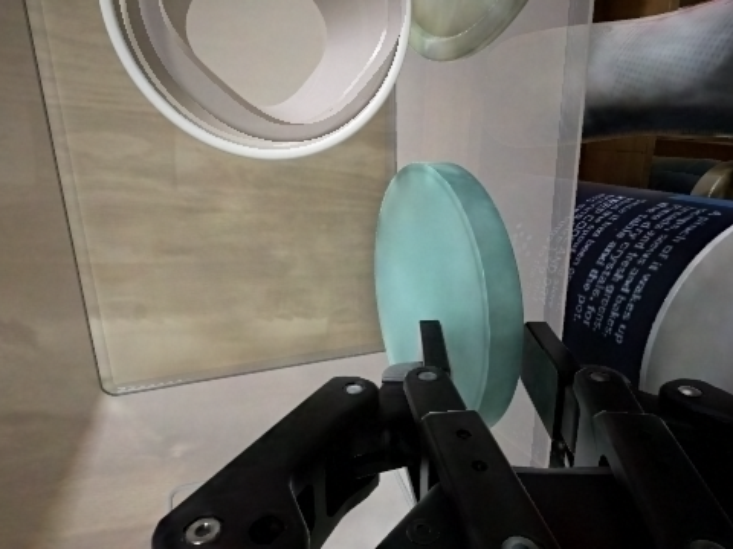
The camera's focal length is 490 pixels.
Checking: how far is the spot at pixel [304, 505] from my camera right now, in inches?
3.9 inches

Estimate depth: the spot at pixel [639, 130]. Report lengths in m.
0.176 meters

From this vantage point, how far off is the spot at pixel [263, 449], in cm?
9.4 centimeters

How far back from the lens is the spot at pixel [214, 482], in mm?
86 millimeters

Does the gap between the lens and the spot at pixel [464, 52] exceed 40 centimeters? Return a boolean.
False

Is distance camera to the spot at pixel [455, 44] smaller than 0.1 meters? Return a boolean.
False

